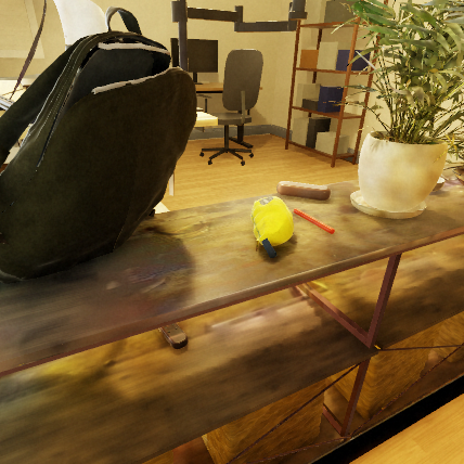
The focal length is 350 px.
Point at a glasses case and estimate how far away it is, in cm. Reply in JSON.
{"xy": [320, 194], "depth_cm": 86.6}
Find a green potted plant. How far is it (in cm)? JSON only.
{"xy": [402, 177], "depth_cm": 73.4}
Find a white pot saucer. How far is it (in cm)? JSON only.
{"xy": [416, 211], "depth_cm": 78.3}
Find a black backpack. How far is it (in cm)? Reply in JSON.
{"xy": [41, 213], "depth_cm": 47.3}
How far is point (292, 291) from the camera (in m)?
1.069
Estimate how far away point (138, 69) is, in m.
0.552
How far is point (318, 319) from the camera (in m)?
0.955
